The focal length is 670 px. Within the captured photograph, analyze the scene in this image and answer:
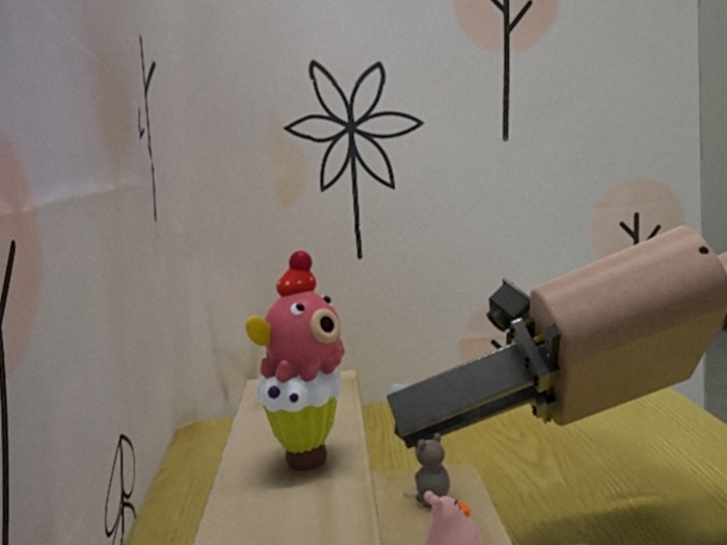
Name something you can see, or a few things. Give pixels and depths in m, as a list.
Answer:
- small pink duck figurine [460, 544]: 0.291 m
- grey figurine [430, 475]: 0.351 m

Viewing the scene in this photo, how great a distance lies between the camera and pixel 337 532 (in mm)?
229

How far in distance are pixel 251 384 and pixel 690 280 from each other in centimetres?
24.2

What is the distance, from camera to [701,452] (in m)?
0.609

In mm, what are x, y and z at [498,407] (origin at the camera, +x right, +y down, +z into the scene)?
(85, 84, 431)

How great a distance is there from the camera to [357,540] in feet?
0.733

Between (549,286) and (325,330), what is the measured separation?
164mm

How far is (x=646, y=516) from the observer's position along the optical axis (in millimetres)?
520

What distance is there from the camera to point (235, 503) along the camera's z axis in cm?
25.2

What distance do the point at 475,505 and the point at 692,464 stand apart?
0.329 m

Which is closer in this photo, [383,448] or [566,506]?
[566,506]

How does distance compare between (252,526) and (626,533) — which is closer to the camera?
(252,526)

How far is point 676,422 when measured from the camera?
2.199 feet

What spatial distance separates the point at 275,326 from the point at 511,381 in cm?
19.5

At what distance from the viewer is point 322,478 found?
265mm

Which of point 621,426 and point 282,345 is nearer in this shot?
point 282,345

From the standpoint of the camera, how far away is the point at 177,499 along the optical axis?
597 mm

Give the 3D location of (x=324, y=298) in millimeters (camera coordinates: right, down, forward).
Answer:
(-15, 10, 267)
